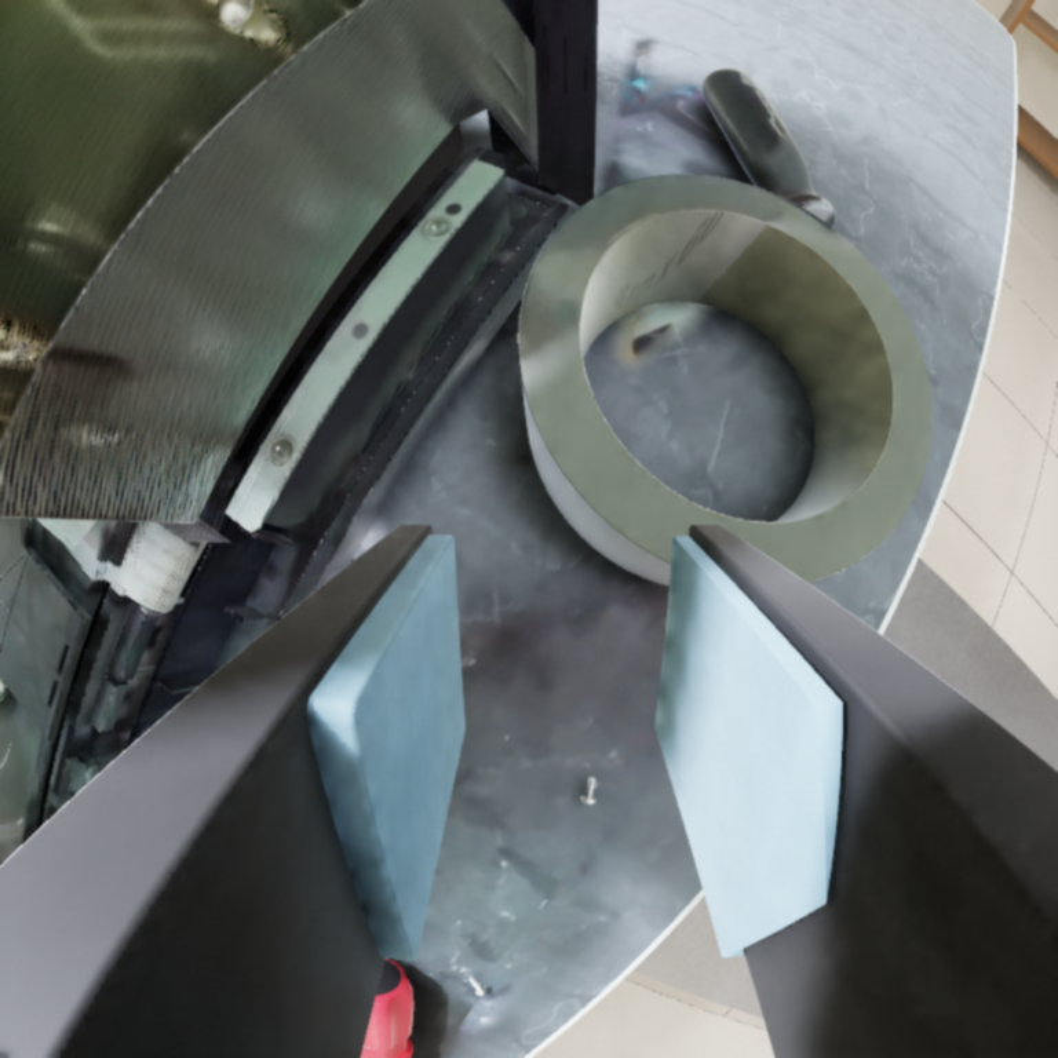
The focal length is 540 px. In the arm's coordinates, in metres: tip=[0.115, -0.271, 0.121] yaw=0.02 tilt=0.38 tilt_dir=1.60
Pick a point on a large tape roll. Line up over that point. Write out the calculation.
Large tape roll: pixel (642, 236)
Spot straight below the gripper: (550, 615)
Error right in the image ≈ 0.026 m
Error up in the image ≈ 0.103 m
Image right, in the arm's axes = (cos(yaw), sin(yaw)) = (cos(0.02), sin(0.02)) = (1.000, 0.020)
Image up, in the arm's axes = (-sin(yaw), cos(yaw)) = (-0.020, 1.000)
Move = error right · image right + error up · image up = 0.026 · (1.000, 0.020) + 0.103 · (-0.020, 1.000) = (0.024, 0.104) m
New position = tip + move = (0.115, -0.271) + (0.024, 0.104) = (0.139, -0.167) m
Distance to move = √(0.024² + 0.104²) = 0.107 m
Lined up already (within 0.02 m)? 0.107 ≥ 0.02, so no
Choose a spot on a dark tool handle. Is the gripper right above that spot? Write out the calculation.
Dark tool handle: pixel (739, 105)
Spot straight below the gripper: (550, 615)
Error right in the image ≈ 0.084 m
Error up in the image ≈ 0.208 m
Image right, in the arm's axes = (cos(yaw), sin(yaw)) = (cos(0.02), sin(0.02)) = (1.000, 0.020)
Image up, in the arm's axes = (-sin(yaw), cos(yaw)) = (-0.020, 1.000)
Move = error right · image right + error up · image up = 0.084 · (1.000, 0.020) + 0.208 · (-0.020, 1.000) = (0.080, 0.210) m
New position = tip + move = (0.115, -0.271) + (0.080, 0.210) = (0.195, -0.061) m
Distance to move = √(0.080² + 0.210²) = 0.225 m
Lined up (within 0.02 m)? 0.225 ≥ 0.02, so no
